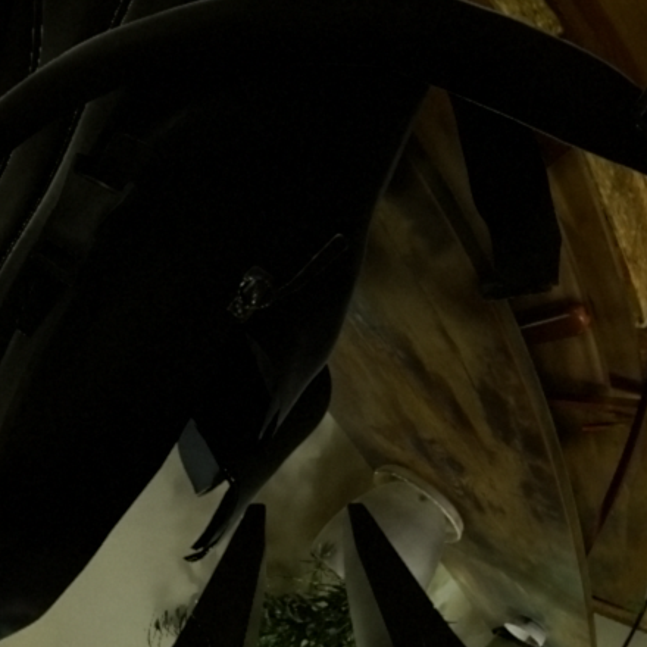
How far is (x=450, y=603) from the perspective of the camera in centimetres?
77.3

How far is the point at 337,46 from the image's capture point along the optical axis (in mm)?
104

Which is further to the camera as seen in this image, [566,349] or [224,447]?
[566,349]

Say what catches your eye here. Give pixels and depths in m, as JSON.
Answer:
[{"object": "black bag", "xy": [253, 150], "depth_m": 0.108}, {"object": "white pot saucer", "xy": [452, 513], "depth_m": 0.472}]

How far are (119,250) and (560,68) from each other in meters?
0.160

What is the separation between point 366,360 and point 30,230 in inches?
12.83

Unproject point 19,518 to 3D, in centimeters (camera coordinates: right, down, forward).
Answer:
(-8.5, 5.3, 8.5)

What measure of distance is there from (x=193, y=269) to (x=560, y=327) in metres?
0.590

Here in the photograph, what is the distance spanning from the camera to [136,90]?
12.2 centimetres

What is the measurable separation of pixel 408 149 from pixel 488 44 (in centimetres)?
10.3

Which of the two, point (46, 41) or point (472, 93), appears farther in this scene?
point (46, 41)

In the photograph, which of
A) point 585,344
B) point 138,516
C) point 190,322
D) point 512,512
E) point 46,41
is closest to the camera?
point 190,322

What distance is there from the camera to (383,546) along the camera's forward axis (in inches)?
3.10

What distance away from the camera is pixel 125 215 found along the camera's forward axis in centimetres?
10.0

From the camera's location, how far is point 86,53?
97 millimetres

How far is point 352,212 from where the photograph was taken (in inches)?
5.91

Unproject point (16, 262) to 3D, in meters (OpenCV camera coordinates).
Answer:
(-0.115, -0.027, 0.127)

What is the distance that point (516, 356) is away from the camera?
0.851 feet
